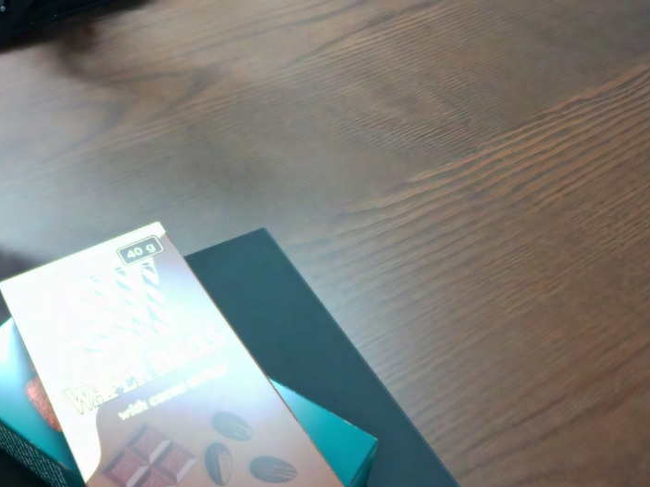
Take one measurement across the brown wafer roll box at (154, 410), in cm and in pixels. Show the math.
Real span ≈ 7.4 cm
Opposite edges: (69, 447), (259, 365)
Apparent span = √((259 - 69)² + (447 - 365)²) = 207 px
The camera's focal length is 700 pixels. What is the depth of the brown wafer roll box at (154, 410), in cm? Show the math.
Distance from the camera = focal length · real span / apparent span = 700 · 7.4 / 207 = 25.0 cm
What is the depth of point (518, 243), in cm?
50.4
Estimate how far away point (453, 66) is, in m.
0.659
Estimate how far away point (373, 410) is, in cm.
32.1
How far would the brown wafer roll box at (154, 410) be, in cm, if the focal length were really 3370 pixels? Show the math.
Distance from the camera = focal length · real span / apparent span = 3370 · 7.4 / 207 = 120.5 cm
